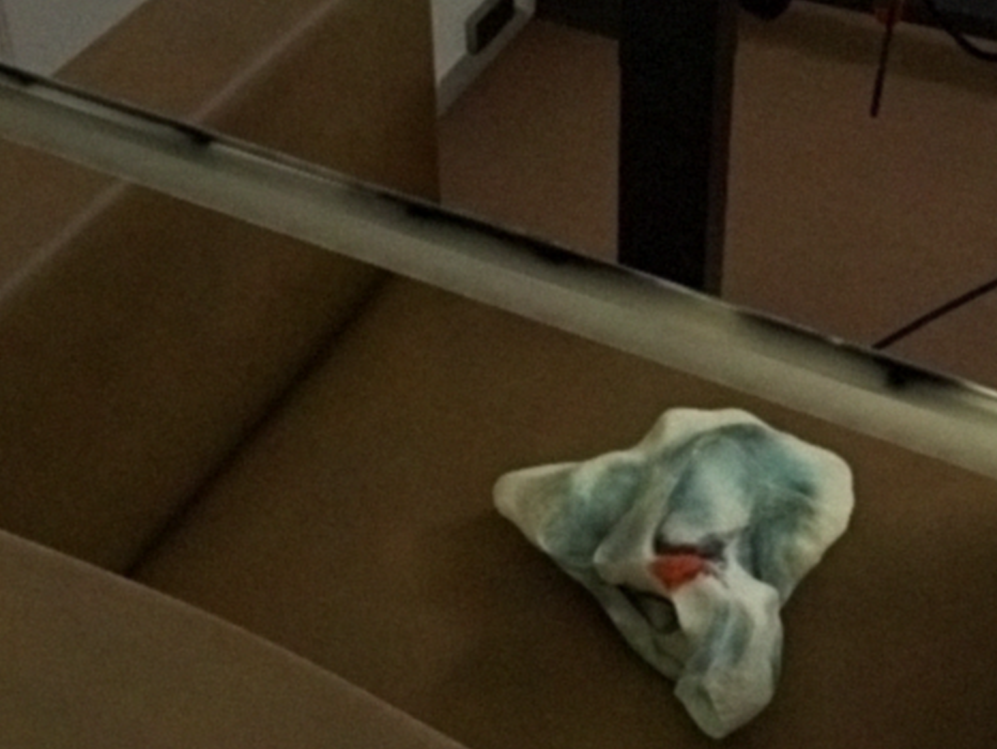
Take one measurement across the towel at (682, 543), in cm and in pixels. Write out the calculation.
True size ≈ 15.4 cm
Endpoints: (608, 613), (797, 438)
Size in the image = √((797 - 608)² + (613 - 438)²) = 258 px
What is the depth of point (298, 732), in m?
0.675
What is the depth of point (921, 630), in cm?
121.1
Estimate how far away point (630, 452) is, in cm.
122.9
